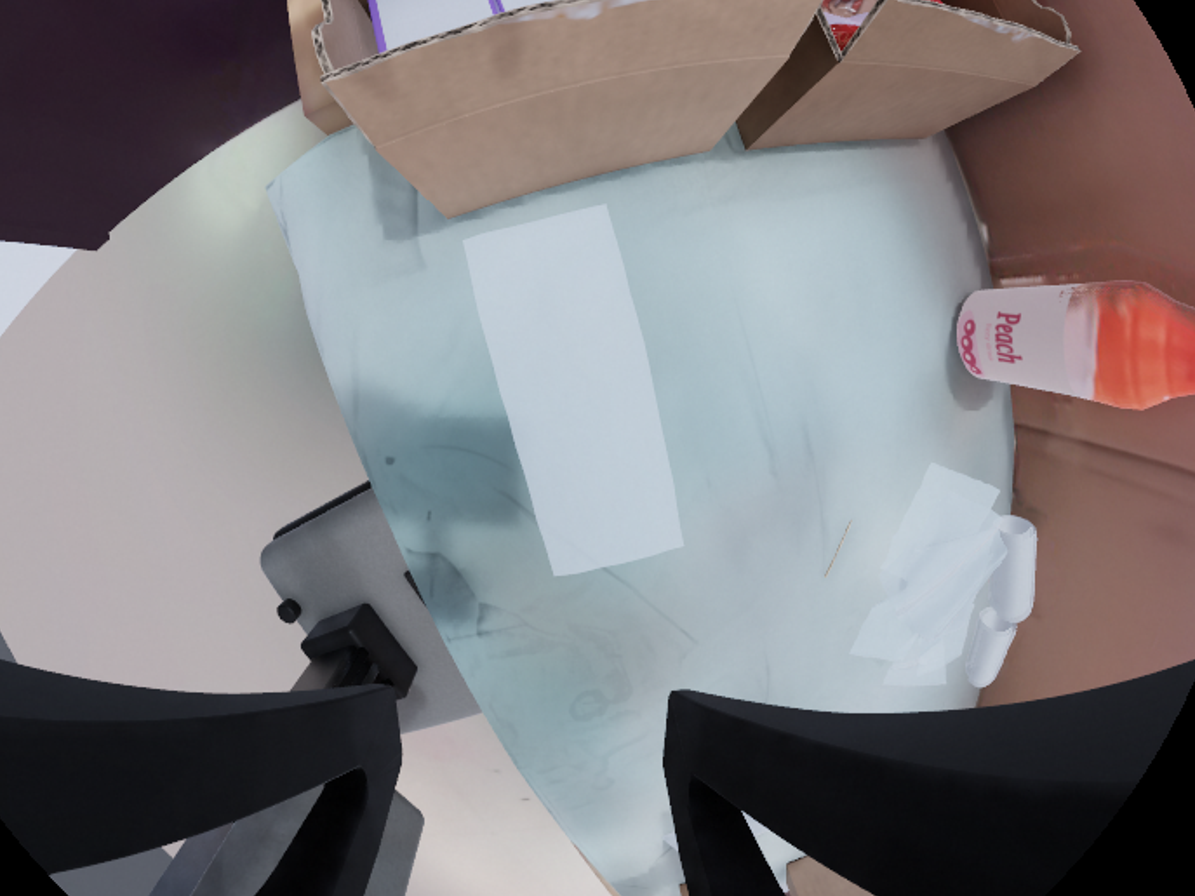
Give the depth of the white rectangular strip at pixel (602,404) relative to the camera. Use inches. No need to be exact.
13 inches.

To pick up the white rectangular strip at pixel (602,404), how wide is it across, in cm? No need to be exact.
10 centimetres.

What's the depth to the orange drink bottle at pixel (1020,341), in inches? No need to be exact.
10 inches.

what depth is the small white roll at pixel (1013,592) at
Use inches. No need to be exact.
12 inches.

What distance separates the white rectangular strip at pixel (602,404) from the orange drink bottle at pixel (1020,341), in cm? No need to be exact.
34 centimetres.

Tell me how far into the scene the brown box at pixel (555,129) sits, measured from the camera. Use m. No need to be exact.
0.22 metres.

